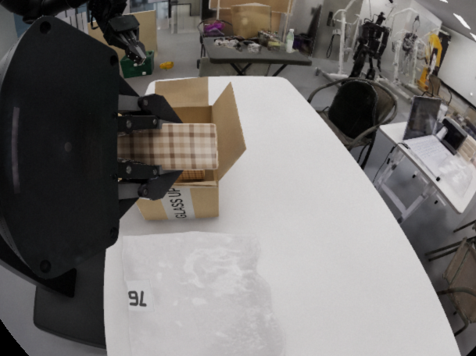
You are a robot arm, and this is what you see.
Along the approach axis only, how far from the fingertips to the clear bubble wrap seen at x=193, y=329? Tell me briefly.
45 mm along the approach axis.

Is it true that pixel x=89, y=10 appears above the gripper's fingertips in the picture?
Yes.

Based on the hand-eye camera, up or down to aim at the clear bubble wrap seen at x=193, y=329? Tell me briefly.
Move the hand down.

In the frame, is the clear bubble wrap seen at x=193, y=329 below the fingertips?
Yes.

